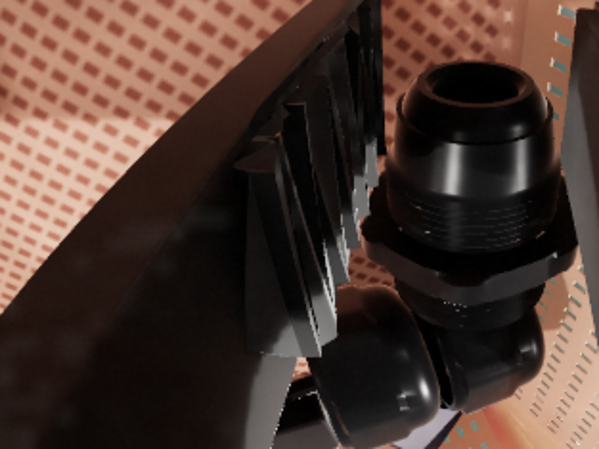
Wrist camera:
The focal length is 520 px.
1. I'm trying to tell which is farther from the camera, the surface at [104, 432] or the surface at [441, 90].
the surface at [441, 90]
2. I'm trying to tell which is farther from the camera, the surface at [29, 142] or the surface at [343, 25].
the surface at [29, 142]
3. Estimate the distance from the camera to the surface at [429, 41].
approx. 9.1 centimeters
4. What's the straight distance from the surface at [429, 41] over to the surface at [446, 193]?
approx. 3.3 centimeters
